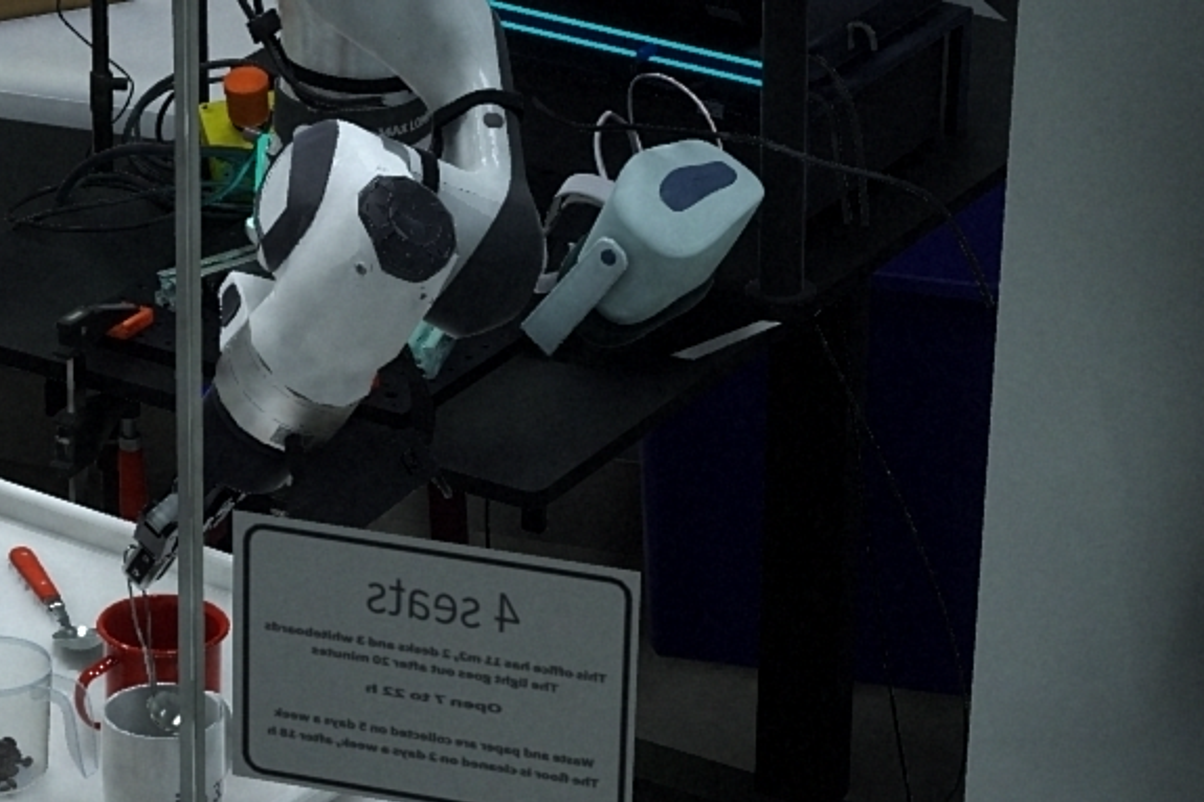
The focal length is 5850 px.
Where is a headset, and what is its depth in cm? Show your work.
Position in the image: (669, 187)
Edges: (578, 334), (691, 140)
Size in the image = sqrt((691 - 578)^2 + (334 - 140)^2) = 225 px
Physical size ≈ 17.7 cm
Depth = focal length * physical size / size in the image = 5850 * 17.7 / 225 = 460.2 cm
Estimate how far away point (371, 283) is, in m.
3.574
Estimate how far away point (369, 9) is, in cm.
379.8
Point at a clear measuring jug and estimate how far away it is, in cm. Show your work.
Position in the image: (7, 685)
Edges: (4, 636), (21, 788)
Size in the image = sqrt((21 - 4)^2 + (788 - 636)^2) = 153 px
Physical size ≈ 10.8 cm
Depth = focal length * physical size / size in the image = 5850 * 10.8 / 153 = 412.9 cm
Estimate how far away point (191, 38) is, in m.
2.695
